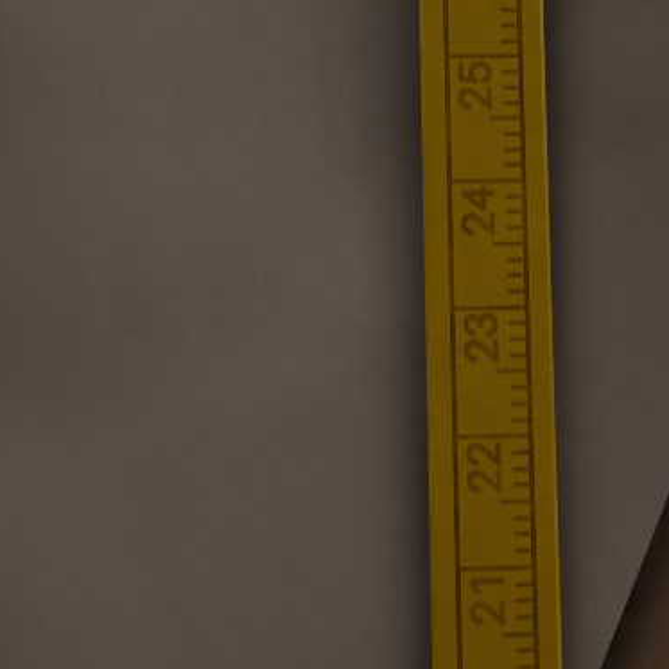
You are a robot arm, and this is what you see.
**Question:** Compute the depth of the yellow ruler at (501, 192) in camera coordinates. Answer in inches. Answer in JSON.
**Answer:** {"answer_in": 9.3}

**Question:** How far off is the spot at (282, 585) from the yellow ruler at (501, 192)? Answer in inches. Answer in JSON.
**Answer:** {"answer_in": 3.6}

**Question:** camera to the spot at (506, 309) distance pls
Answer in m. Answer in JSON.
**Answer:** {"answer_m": 0.234}

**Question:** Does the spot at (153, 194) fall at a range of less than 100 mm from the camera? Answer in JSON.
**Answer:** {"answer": false}

